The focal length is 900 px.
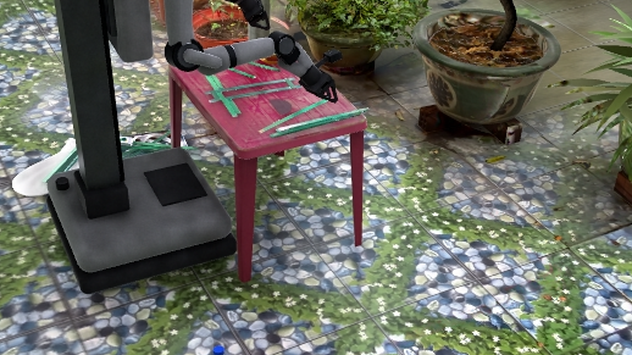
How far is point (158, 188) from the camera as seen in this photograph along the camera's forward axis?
9.417 feet

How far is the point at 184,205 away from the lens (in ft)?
9.22

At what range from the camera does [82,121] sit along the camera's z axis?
258.5cm

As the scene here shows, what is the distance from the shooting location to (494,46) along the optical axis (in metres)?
3.53

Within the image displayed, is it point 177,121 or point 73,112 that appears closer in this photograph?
point 73,112

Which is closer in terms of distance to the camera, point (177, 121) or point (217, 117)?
point (217, 117)

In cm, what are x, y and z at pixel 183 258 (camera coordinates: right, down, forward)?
(-40.3, 24.6, 275.8)

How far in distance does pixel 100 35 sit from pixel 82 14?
0.08 metres

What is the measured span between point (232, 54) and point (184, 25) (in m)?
0.16

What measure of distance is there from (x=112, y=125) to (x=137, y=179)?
1.073 feet

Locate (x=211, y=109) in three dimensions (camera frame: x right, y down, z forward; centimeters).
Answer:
(-31.6, -20.7, 274.6)

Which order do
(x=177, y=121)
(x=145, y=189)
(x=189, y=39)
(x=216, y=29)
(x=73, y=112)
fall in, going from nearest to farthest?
(x=189, y=39) → (x=73, y=112) → (x=145, y=189) → (x=177, y=121) → (x=216, y=29)

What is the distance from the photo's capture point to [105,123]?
8.598 feet

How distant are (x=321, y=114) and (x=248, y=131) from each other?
0.794ft

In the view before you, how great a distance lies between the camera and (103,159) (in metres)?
2.68

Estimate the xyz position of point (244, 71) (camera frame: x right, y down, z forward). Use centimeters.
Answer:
(-23.3, -34.7, 295.4)

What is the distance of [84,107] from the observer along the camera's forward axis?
2.57 m

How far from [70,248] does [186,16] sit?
0.88 meters

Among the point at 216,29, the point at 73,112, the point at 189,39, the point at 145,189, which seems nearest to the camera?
the point at 189,39

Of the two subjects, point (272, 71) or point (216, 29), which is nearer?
point (272, 71)

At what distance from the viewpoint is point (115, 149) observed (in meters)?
2.68

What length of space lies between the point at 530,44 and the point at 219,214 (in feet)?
5.12

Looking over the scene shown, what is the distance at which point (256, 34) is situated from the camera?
3571 mm
